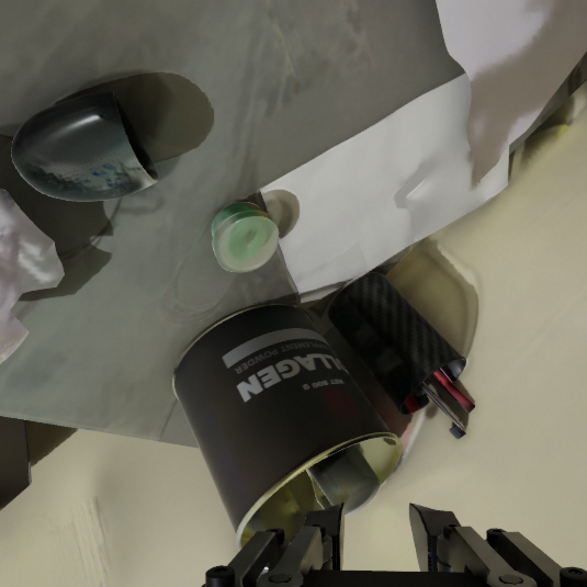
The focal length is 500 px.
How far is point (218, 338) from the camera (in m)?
0.367
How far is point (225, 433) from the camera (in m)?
0.331
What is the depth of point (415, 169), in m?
0.376
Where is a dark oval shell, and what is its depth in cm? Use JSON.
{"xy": [61, 144], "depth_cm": 20.9}
